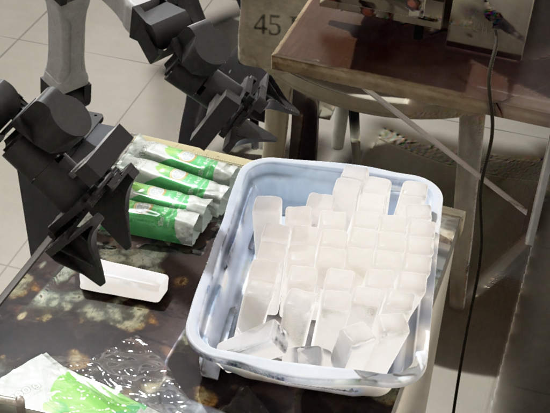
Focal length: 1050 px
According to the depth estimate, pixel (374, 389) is 145 centimeters from the camera.
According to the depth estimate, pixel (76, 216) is 131 centimeters from the camera.
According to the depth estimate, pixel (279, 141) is 279 centimeters from the camera.
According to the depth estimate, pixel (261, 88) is 153 centimeters from the camera.
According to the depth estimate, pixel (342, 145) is 356 centimeters from the camera.
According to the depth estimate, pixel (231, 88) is 154 centimeters from the camera.
